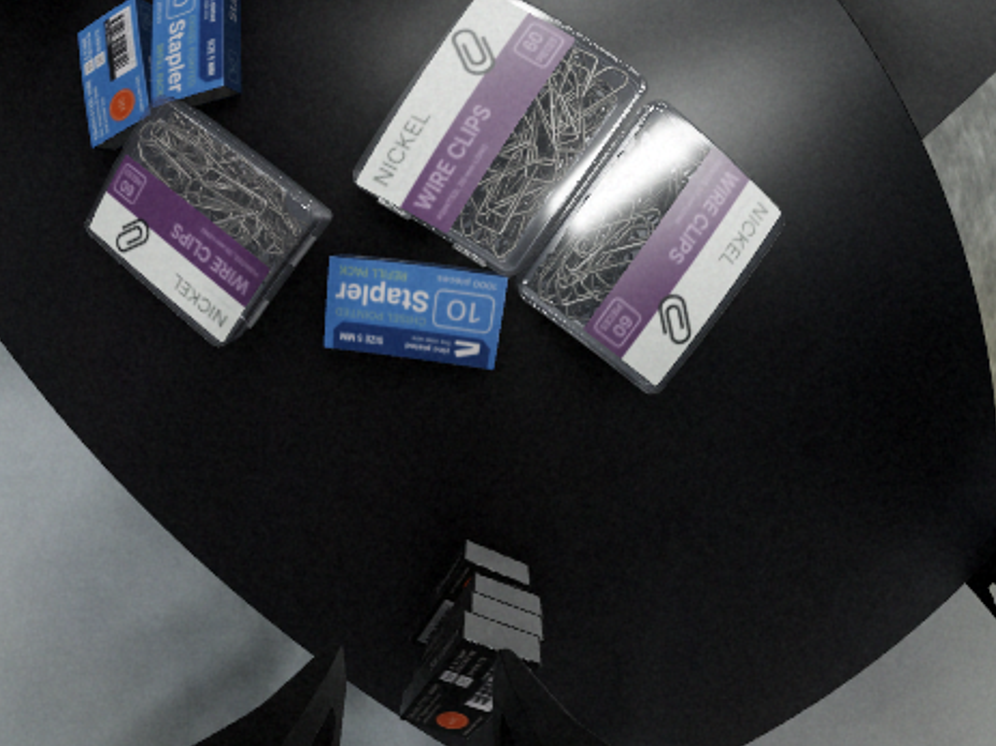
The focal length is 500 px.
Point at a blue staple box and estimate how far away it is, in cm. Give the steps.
Pixel: (371, 310)
Endpoints: (327, 298), (501, 321)
Size in the image = sqrt((501 - 327)^2 + (321 - 298)^2) = 176 px
Physical size: about 5.0 cm
Depth = focal length * physical size / size in the image = 500 * 5.0 / 176 = 14.2 cm
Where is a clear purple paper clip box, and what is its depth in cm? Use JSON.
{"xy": [646, 194], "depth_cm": 10.5}
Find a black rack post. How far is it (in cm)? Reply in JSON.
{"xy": [973, 579], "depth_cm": 17.0}
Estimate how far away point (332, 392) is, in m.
0.16
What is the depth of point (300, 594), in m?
0.20
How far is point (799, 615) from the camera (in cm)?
18.7
